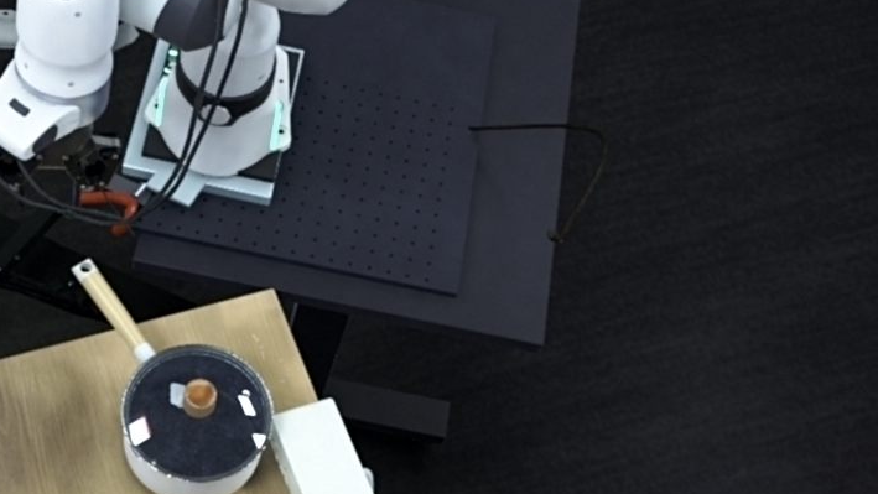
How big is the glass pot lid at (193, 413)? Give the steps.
Actual span ≈ 17.1 cm
Edge pixels: (120, 413), (273, 413)
Span in pixels = 273 - 120 = 153 px
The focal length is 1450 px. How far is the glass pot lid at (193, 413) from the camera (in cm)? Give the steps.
Distance from the camera = focal length · actual span / span in pixels = 1450 · 17.1 / 153 = 162.1 cm
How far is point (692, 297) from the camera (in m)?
2.716
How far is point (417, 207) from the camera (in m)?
1.857
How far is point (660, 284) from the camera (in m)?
2.722
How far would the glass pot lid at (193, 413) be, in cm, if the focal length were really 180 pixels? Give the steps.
Distance from the camera = focal length · actual span / span in pixels = 180 · 17.1 / 153 = 20.1 cm
